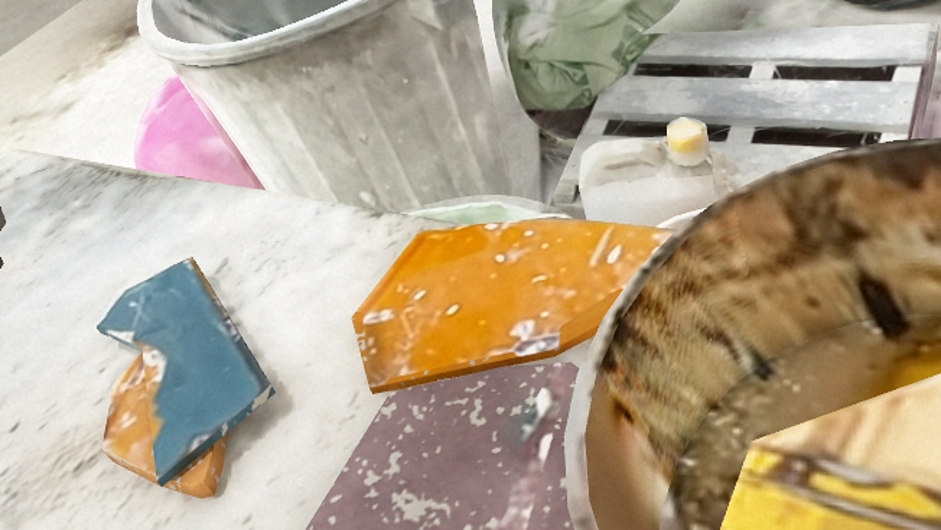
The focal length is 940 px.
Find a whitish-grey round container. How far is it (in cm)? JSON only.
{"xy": [279, 42], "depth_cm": 116.6}
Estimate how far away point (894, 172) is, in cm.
28.2
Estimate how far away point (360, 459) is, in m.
0.331
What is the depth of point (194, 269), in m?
0.425
